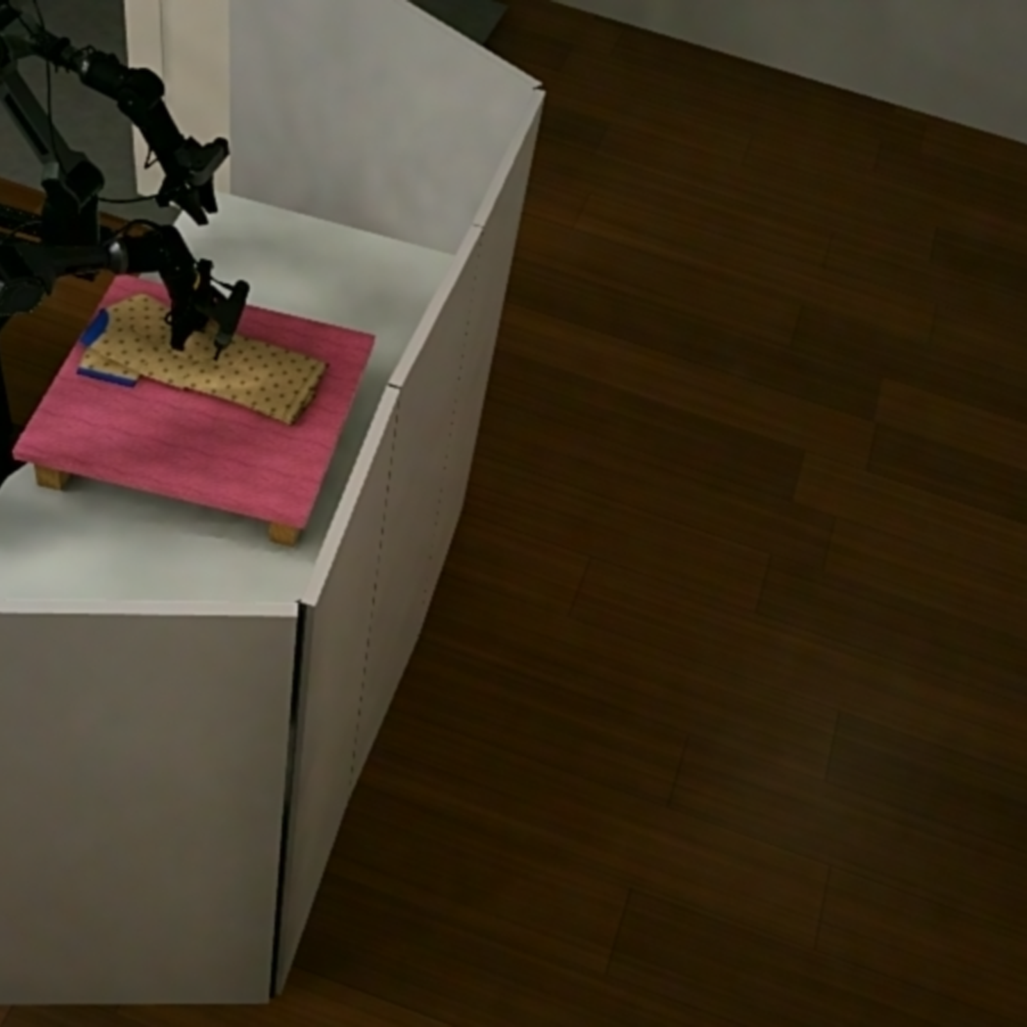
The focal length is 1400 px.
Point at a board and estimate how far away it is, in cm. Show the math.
Location: (250, 455)
Edges: (58, 374), (336, 441)
Size in the image = sqrt((336 - 58)^2 + (441 - 374)^2) = 286 px
Actual size: about 47.0 cm
Depth = focal length * actual size / size in the image = 1400 * 47.0 / 286 = 230.1 cm
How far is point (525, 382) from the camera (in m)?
3.675
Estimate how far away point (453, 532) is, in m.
3.298
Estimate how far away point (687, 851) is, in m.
2.861
